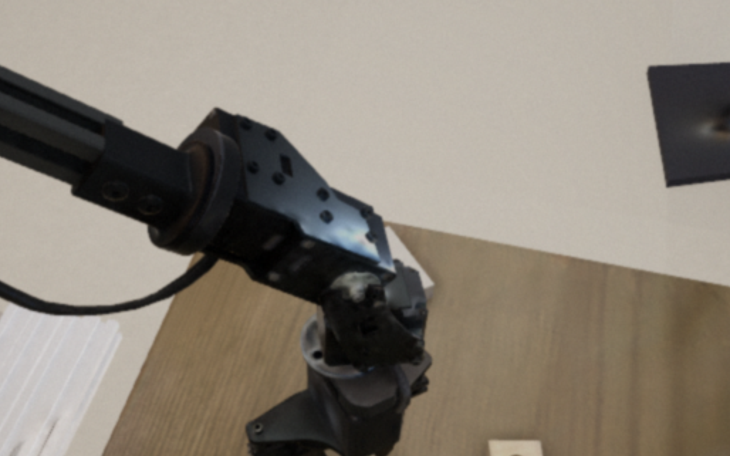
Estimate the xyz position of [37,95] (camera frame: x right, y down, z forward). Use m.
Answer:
(-0.106, -0.043, 0.296)

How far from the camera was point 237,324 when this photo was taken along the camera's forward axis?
2.014ft

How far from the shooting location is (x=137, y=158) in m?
0.310

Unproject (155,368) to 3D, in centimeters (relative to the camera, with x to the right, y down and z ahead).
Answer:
(-13.4, 9.0, 58.9)

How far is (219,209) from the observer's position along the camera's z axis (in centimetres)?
31.7

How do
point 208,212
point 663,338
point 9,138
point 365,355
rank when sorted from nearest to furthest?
point 9,138
point 208,212
point 365,355
point 663,338

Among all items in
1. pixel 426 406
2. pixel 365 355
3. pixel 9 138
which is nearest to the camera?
pixel 9 138

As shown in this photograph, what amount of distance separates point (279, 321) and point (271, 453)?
16.8 cm

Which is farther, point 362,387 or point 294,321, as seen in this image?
point 294,321

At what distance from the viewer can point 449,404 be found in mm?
578

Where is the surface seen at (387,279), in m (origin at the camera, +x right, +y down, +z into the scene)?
(0.009, 0.020, 0.367)

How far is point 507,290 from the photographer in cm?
63.9

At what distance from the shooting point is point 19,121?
0.937ft

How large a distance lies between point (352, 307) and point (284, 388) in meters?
0.230

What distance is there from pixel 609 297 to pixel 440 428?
0.157m

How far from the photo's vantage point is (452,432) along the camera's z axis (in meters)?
0.565

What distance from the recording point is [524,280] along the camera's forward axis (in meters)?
0.645

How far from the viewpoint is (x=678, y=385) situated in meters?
0.592

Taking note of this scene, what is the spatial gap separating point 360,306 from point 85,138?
130mm

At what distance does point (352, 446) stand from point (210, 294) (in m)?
0.235

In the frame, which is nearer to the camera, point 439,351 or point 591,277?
point 439,351

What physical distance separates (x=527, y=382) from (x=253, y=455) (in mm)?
208

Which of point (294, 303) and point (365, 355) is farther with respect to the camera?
point (294, 303)
